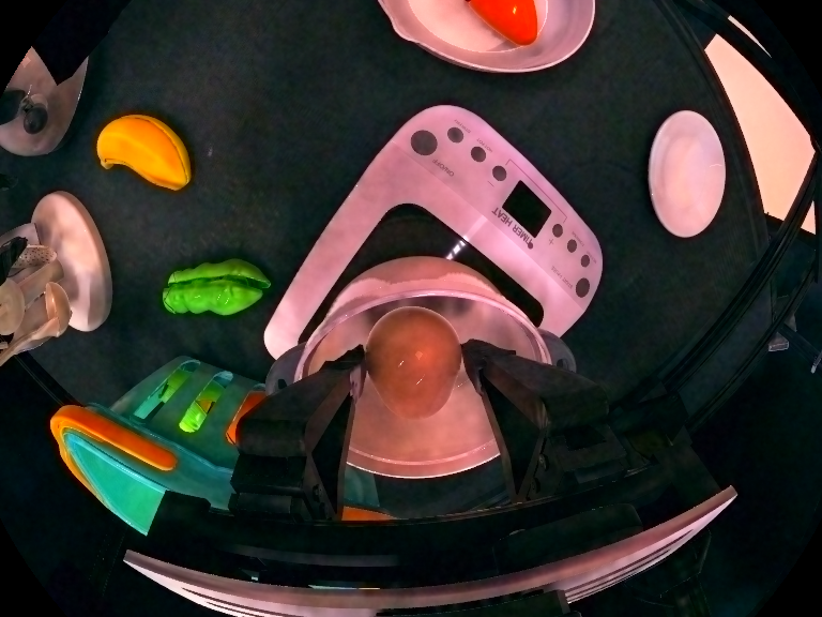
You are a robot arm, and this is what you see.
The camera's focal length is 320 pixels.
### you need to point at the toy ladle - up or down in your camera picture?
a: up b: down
a

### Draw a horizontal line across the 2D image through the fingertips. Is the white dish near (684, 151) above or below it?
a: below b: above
b

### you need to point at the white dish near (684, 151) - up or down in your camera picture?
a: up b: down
a

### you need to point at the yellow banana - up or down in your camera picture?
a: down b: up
b

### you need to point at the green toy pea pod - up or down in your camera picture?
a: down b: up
b

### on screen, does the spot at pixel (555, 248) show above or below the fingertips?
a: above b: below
a

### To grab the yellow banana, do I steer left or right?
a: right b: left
b

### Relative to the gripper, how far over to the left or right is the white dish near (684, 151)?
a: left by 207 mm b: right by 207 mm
b

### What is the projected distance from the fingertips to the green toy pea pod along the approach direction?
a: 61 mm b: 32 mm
b

